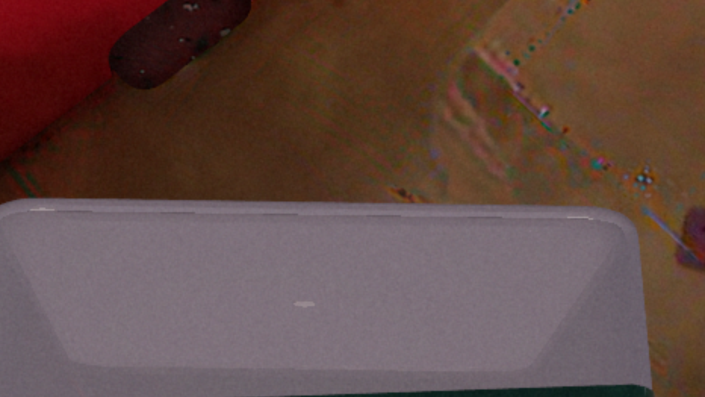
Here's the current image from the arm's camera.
(1) Depth-wise, which is further back, the spot at (599, 390) or the spot at (206, 125)?
Solution: The spot at (206, 125)
(2) camera to the spot at (345, 43) distance pls
Solution: 15.2 in
(3) How far does the camera sit from the spot at (285, 173)?
Solution: 14.7 in
